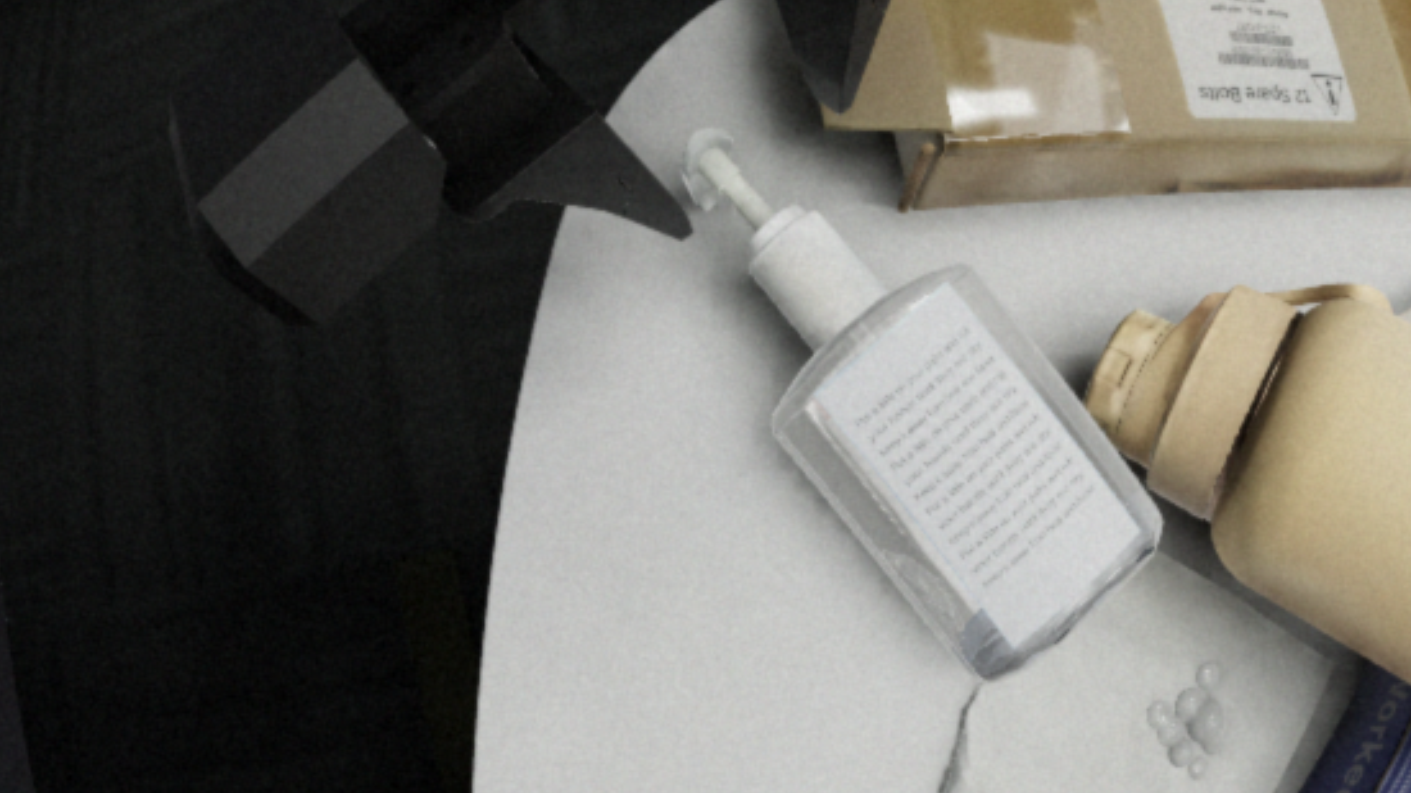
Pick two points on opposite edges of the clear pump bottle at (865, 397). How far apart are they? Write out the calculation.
True size ≈ 7.2 cm
Opposite edges: (792, 457), (995, 293)
Apparent size = √((995 - 792)² + (457 - 293)²) = 261 px
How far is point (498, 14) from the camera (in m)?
0.135
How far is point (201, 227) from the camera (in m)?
0.127
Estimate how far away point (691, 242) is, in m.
0.290
